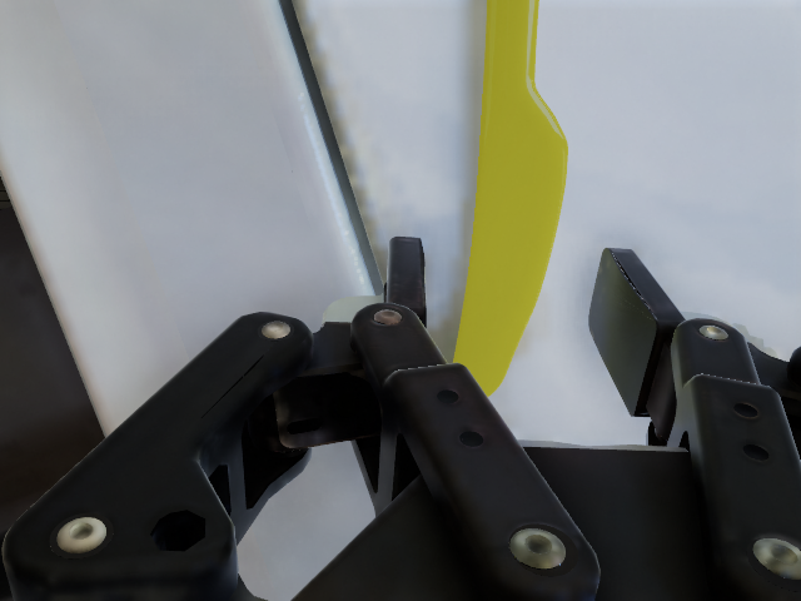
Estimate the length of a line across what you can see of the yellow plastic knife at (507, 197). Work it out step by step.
True size ≈ 2.2 cm
Edge pixels: (475, 194), (561, 203)
Size in the image = √((561 - 475)² + (203 - 194)²) = 86 px
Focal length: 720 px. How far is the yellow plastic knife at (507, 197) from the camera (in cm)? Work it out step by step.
Distance = focal length · true size / size in the image = 720 · 2.2 / 86 = 18.4 cm
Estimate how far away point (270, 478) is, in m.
0.12
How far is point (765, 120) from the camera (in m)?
0.18
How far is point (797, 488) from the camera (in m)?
0.08
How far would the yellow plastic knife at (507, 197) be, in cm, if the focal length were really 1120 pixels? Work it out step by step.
Distance = focal length · true size / size in the image = 1120 · 2.2 / 86 = 28.7 cm
